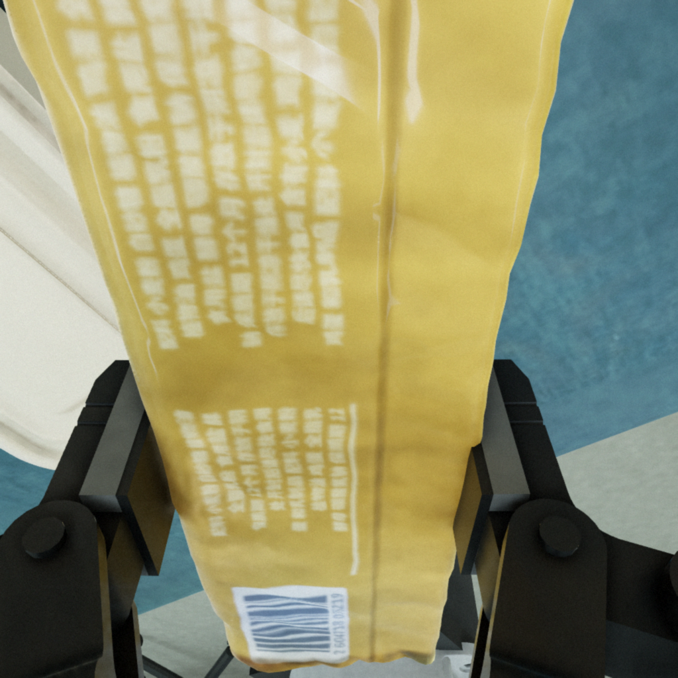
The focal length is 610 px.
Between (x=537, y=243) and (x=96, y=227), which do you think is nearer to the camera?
(x=96, y=227)

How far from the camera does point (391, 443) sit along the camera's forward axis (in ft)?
0.30

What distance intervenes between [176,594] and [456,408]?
1.409ft

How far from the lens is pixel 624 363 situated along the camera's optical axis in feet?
0.97

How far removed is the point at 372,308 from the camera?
0.236ft

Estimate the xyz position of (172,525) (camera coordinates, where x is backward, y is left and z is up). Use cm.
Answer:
(-39.2, 10.7, -12.0)

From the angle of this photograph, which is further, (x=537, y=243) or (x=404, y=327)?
(x=537, y=243)

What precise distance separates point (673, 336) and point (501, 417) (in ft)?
0.76

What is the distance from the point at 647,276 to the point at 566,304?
3.5cm

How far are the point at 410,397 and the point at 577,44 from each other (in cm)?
17.4

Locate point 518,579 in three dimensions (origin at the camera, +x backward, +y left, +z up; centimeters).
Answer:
(-7.3, -2.1, -2.9)

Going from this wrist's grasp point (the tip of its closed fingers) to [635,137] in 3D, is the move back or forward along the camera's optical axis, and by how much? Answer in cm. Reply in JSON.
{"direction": "forward", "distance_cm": 10.9}

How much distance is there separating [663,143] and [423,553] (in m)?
0.19

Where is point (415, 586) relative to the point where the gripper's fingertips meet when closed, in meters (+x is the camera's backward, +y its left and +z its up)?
(-0.004, -0.019, -0.040)

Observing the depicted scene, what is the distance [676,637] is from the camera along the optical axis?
0.07 metres

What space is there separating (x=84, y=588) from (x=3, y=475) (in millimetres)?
338

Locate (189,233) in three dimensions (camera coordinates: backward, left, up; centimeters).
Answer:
(-6.5, 1.6, 1.1)

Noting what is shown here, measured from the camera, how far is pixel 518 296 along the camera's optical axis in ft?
0.89

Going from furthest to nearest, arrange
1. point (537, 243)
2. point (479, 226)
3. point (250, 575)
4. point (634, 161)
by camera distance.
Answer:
1. point (537, 243)
2. point (634, 161)
3. point (250, 575)
4. point (479, 226)

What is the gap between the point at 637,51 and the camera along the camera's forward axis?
8.05 inches

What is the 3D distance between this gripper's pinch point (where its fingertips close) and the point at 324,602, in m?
0.04

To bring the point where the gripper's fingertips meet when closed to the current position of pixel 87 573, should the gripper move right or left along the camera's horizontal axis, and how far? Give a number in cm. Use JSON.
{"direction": "left", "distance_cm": 2.6}

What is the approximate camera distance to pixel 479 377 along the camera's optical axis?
0.08m

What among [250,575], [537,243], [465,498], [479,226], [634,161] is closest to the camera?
[479,226]

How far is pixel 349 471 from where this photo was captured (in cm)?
9.4

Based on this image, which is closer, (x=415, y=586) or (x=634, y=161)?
(x=415, y=586)

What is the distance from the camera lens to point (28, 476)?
0.36 meters
